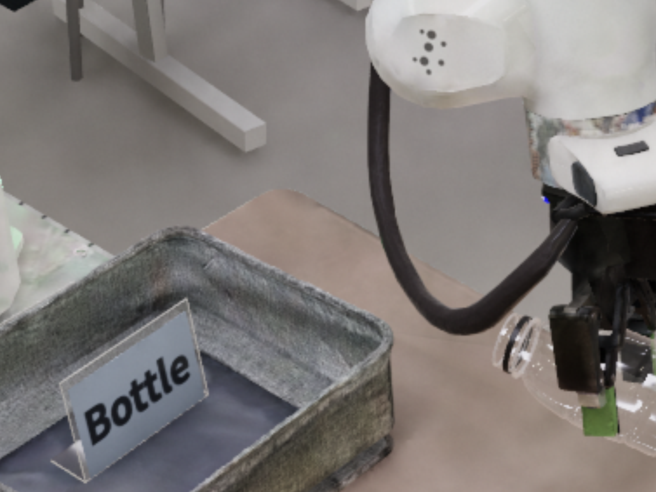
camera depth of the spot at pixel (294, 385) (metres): 1.59
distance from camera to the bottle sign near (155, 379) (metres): 1.55
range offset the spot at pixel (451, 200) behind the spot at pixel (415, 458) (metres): 1.73
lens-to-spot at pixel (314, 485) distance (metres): 1.51
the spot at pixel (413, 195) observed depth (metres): 3.29
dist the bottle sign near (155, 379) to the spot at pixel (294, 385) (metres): 0.10
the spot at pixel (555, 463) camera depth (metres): 1.55
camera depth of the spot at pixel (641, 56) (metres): 1.37
